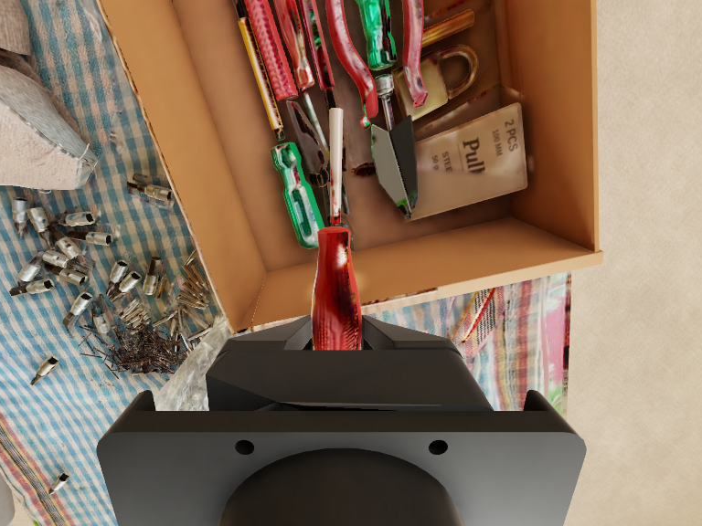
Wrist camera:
the red screwdriver at (291,22) depth from viewpoint (centimeters): 20.8
the red handled pliers at (387,161) depth from viewpoint (centimeters): 23.1
the spot at (50,15) depth from viewpoint (centimeters): 21.1
the spot at (47,152) depth from viewpoint (centimeters): 20.1
the spot at (473,321) depth from viewpoint (centimeters): 30.5
